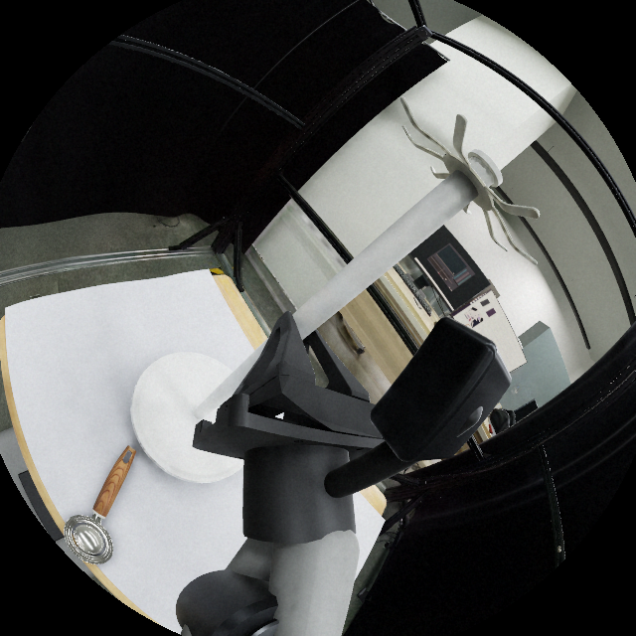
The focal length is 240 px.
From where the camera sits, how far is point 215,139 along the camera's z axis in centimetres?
108.1

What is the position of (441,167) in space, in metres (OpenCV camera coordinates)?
(0.674, -0.820, 0.993)

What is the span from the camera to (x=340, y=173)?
1.29 metres

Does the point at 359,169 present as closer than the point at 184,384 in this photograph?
No

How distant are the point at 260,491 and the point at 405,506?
1439 millimetres

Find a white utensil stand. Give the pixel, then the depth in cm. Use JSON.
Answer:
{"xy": [372, 263], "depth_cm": 13.2}

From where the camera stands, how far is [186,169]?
1.14 m

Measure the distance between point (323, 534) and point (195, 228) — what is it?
1866 millimetres

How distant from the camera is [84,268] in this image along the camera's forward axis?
757 millimetres

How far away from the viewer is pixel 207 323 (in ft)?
1.55

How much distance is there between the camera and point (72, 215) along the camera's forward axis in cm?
74.6

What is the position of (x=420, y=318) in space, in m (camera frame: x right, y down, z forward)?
(0.578, 0.003, 1.254)

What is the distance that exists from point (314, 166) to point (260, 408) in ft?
5.05

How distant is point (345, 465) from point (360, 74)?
148.8 centimetres

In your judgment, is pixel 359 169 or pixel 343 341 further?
pixel 343 341

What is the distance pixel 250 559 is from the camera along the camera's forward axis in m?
0.07

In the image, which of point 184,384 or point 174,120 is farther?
point 174,120

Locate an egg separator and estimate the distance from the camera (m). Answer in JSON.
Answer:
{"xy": [114, 486], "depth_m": 0.174}

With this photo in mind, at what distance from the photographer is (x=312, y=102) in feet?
3.43
